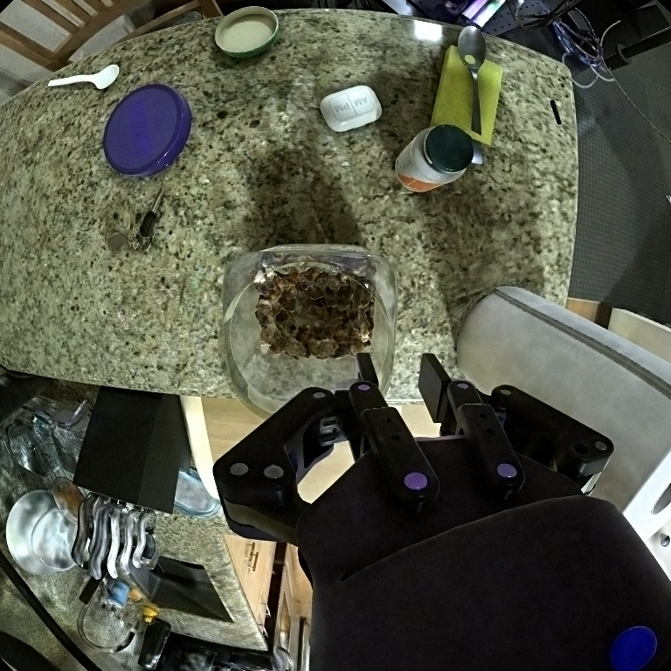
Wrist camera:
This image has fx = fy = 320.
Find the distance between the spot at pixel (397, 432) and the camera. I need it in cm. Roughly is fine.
9
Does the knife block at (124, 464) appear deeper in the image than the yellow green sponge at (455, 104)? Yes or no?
Yes.
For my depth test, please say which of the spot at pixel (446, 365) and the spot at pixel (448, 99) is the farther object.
spot at pixel (446, 365)
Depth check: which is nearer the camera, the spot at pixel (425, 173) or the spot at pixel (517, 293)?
spot at pixel (425, 173)
